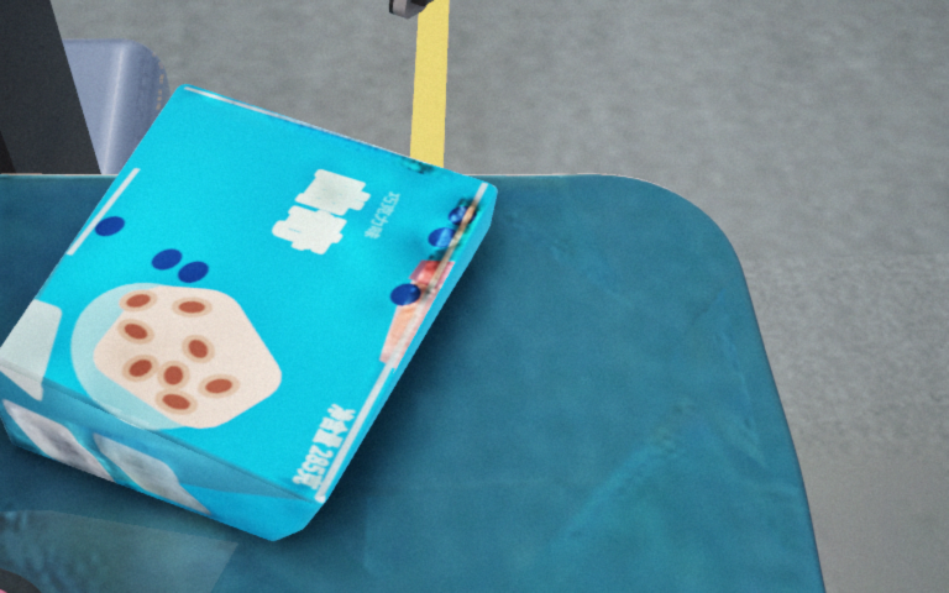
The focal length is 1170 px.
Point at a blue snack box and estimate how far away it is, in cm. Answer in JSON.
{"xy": [223, 221], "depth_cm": 47.0}
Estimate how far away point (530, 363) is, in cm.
49.9
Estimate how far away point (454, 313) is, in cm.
51.3
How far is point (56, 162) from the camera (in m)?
0.82
